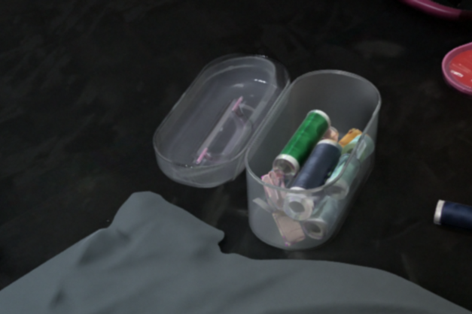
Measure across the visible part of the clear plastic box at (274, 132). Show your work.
Actual size: about 14.3 cm
Endpoints: (194, 78), (360, 190)
Apparent size = sqrt((360 - 194)^2 + (190 - 78)^2) = 200 px
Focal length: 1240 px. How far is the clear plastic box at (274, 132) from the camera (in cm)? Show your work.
Depth = focal length * actual size / apparent size = 1240 * 14.3 / 200 = 88.7 cm
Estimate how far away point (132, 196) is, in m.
0.849
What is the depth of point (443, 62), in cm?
94.7
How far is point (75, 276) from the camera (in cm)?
77.9
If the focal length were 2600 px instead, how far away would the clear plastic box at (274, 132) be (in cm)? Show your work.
Depth = focal length * actual size / apparent size = 2600 * 14.3 / 200 = 185.9 cm
